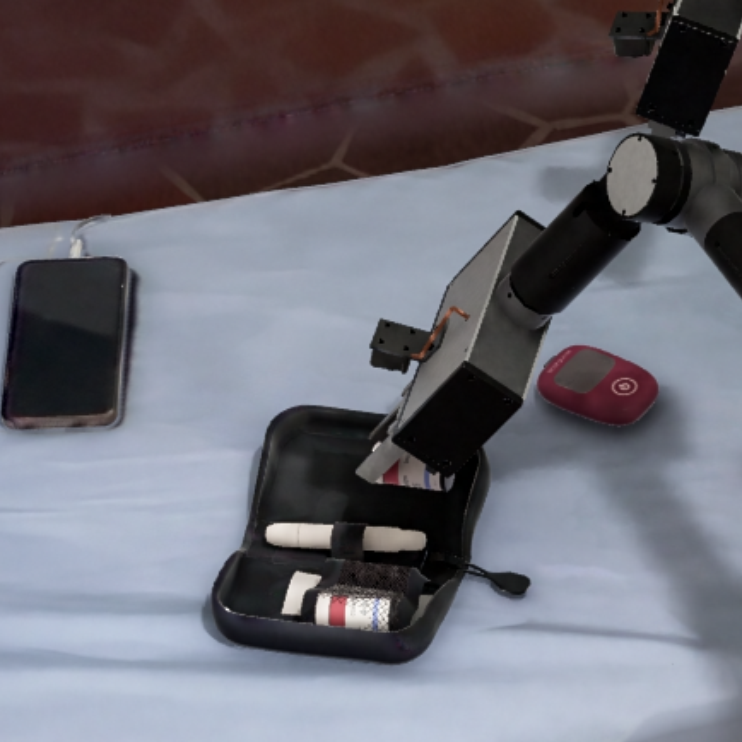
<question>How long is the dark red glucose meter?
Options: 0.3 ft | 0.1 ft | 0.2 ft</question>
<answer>0.3 ft</answer>
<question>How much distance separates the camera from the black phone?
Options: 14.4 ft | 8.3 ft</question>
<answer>8.3 ft</answer>
